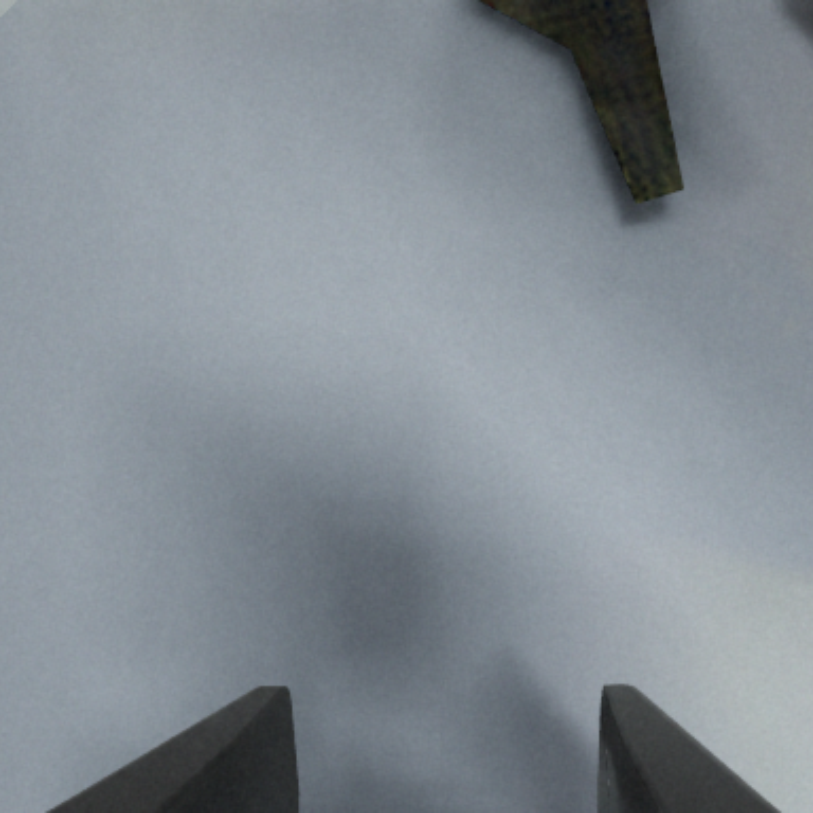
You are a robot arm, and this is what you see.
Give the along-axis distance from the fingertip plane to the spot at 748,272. In the pointing direction, the distance still to close between the jaws and the spot at 748,272 is 0.075 m.
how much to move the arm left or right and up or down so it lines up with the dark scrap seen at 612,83 Aiming the tool tip at the dark scrap seen at 612,83 without moving forward requires 0.020 m right and 0.054 m up.
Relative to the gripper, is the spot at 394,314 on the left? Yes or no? Yes.
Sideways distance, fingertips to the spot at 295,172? The left/right gap between the gripper fingers and the spot at 295,172 measures 0.025 m left.
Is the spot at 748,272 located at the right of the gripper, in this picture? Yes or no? Yes.
